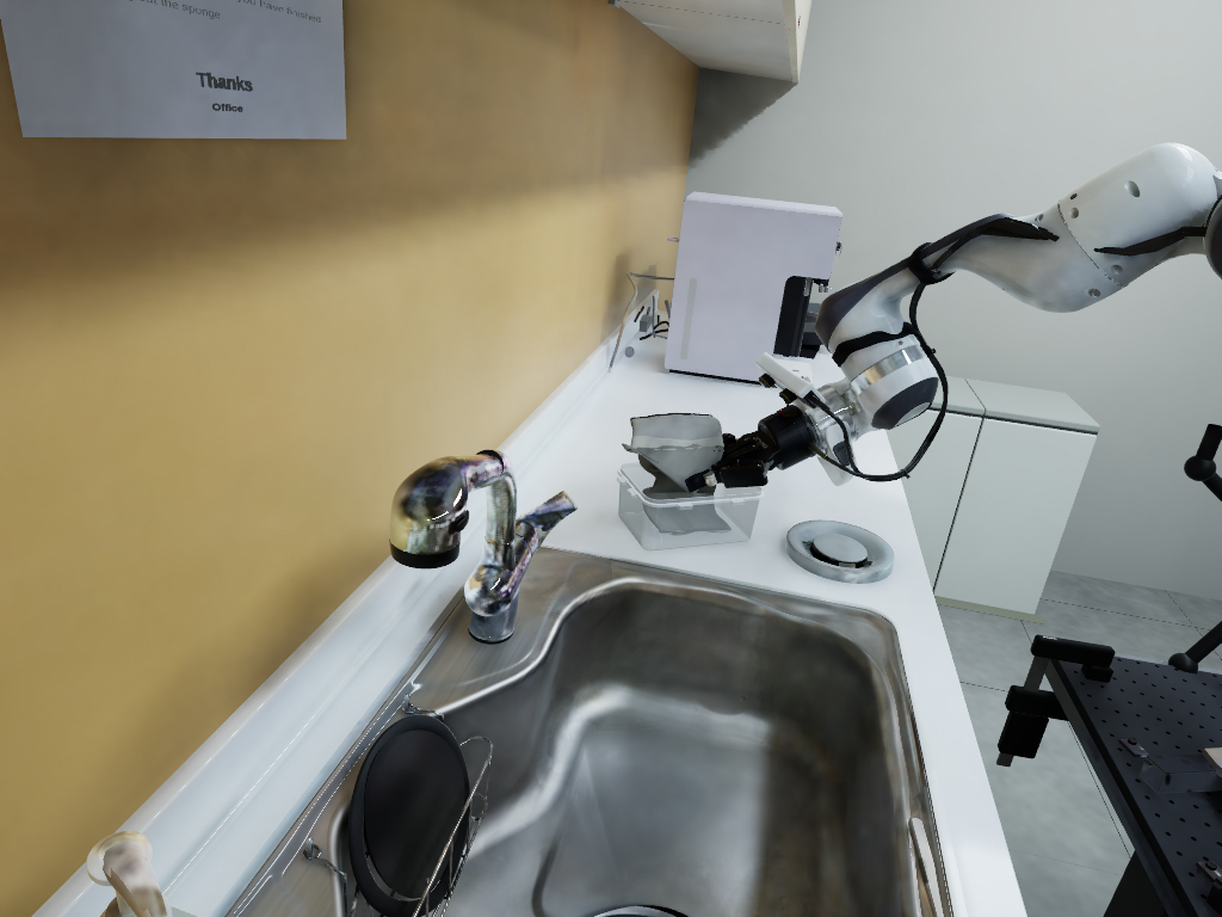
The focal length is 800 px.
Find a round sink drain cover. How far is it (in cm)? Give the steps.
Pixel: (815, 553)
Edge pixels: (786, 541), (893, 562)
Apparent size = sqrt((893 - 786)^2 + (562 - 541)^2) = 109 px
True size ≈ 14.1 cm
Distance = focal length * true size / apparent size = 800 * 14.1 / 109 = 103.5 cm
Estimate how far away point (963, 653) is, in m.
2.403
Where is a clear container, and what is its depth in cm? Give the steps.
Pixel: (654, 523)
Edge pixels: (619, 502), (752, 528)
Apparent size = sqrt((752 - 619)^2 + (528 - 502)^2) = 136 px
True size ≈ 18.6 cm
Distance = focal length * true size / apparent size = 800 * 18.6 / 136 = 109.4 cm
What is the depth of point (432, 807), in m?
0.706
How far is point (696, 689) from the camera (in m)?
1.038
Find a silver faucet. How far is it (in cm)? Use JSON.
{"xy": [500, 608], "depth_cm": 81.3}
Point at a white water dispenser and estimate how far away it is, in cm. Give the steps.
Pixel: (764, 237)
Edge pixels: (735, 381), (758, 198)
Apparent size = sqrt((758 - 735)^2 + (381 - 198)^2) = 184 px
True size ≈ 39.5 cm
Distance = focal length * true size / apparent size = 800 * 39.5 / 184 = 171.7 cm
